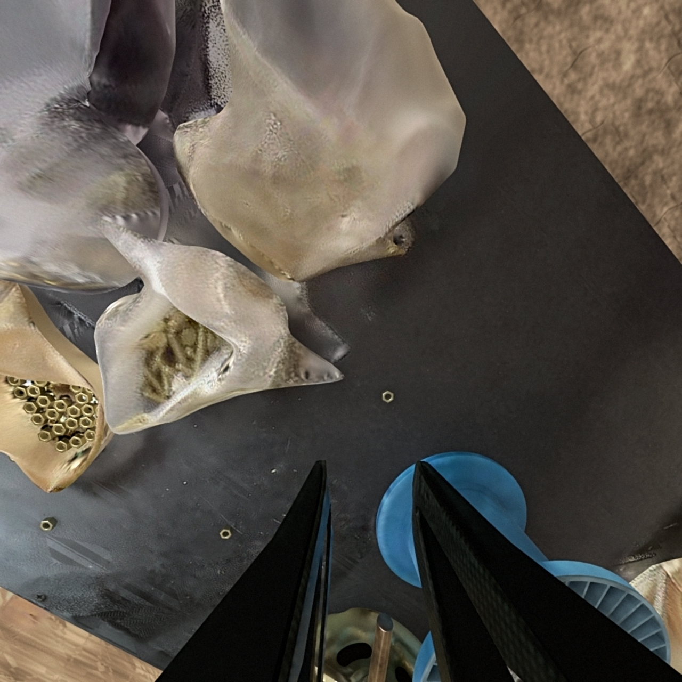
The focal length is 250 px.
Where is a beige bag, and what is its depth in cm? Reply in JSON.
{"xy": [346, 163], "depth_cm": 12.1}
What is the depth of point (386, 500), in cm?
19.7
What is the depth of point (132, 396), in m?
0.136
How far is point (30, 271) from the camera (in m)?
0.122
